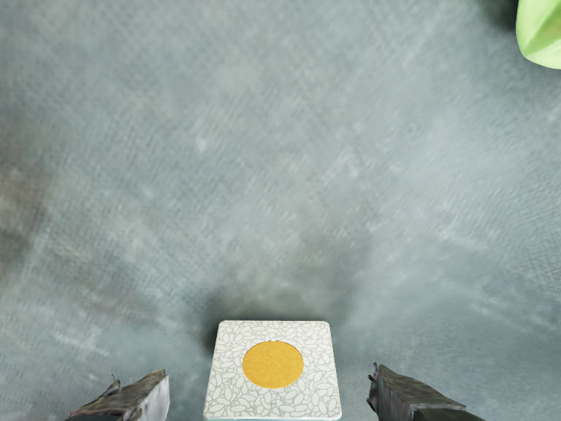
**Please say whether the spot at [114, 244] lies to the right of the robot's hand. (yes/no)**
No.

**Relative to the TCP, is the spot at [472, 204] off to the right? (yes/no)**
Yes.

**From the camera, how far is the spot at [114, 244]?**
13.0 cm.

**In the eye-in-hand camera, how far vertically is the spot at [232, 151] from the gripper's approach line?**
6.7 cm up.

**Where is the spot at [472, 204] vertically relative to where my hand is pointing, in the wrist camera image?**
5.1 cm up.

**Relative to my fingertips, how far to the side is the spot at [232, 151]?**
0.9 cm to the left.

**Estimate how much forward motion is left before the fingertips draw even with the spot at [472, 204].**
1.2 cm.

